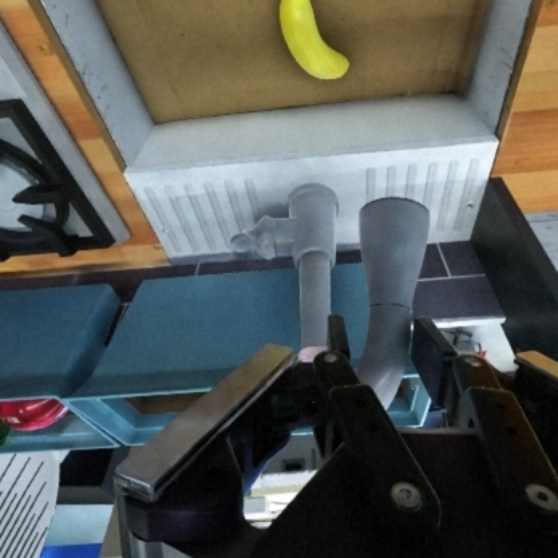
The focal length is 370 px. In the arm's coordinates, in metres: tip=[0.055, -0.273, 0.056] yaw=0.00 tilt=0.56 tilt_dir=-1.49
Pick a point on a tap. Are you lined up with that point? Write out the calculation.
Tap: pixel (386, 250)
Going straight down, the gripper lands at: (373, 311)
Offset right in the image ≈ 0.006 m
Offset up in the image ≈ 0.022 m
Image right, in the arm's axes = (cos(yaw), sin(yaw)) = (cos(0.00), sin(0.00)) = (1.000, 0.000)
Image up, in the arm's axes = (-sin(yaw), cos(yaw)) = (0.000, 1.000)
Move = offset right × image right + offset up × image up = 0.006 × (1.000, 0.000) + 0.022 × (0.000, 1.000) = (0.006, 0.022) m
Goal = tip + move = (0.055, -0.273) + (0.006, 0.022) = (0.061, -0.251) m
Distance to move = √(0.006² + 0.022²) = 0.023 m
Lined up (within 0.02 m)? 0.023 ≥ 0.02, so no
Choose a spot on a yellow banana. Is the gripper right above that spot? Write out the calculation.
Yellow banana: pixel (305, 44)
Going straight down, the gripper lands at: (373, 311)
Offset right in the image ≈ -0.030 m
Offset up in the image ≈ 0.048 m
Image right, in the arm's axes = (cos(yaw), sin(yaw)) = (cos(0.00), sin(0.00)) = (1.000, 0.000)
Image up, in the arm's axes = (-sin(yaw), cos(yaw)) = (0.000, 1.000)
Move = offset right × image right + offset up × image up = -0.030 × (1.000, 0.000) + 0.048 × (0.000, 1.000) = (-0.030, 0.048) m
Goal = tip + move = (0.055, -0.273) + (-0.030, 0.048) = (0.025, -0.225) m
Distance to move = √((-0.030)² + 0.048²) = 0.057 m
Lined up (within 0.02 m)? 0.057 ≥ 0.02, so no
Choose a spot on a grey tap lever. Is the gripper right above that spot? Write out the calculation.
Grey tap lever: pixel (238, 244)
Going straight down, the gripper lands at: (373, 311)
Offset right in the image ≈ -0.077 m
Offset up in the image ≈ -0.037 m, after correcting for the viewing angle (in raw pixels, the point is above the landing spot)
Image right, in the arm's axes = (cos(yaw), sin(yaw)) = (cos(0.00), sin(0.00)) = (1.000, 0.000)
Image up, in the arm's axes = (-sin(yaw), cos(yaw)) = (0.000, 1.000)
Move = offset right × image right + offset up × image up = -0.077 × (1.000, 0.000) + (-0.037) × (0.000, 1.000) = (-0.077, -0.037) m
Goal = tip + move = (0.055, -0.273) + (-0.077, -0.037) = (-0.022, -0.310) m
Distance to move = √((-0.077)² + (-0.037)²) = 0.085 m
Lined up (within 0.02 m)? 0.085 ≥ 0.02, so no
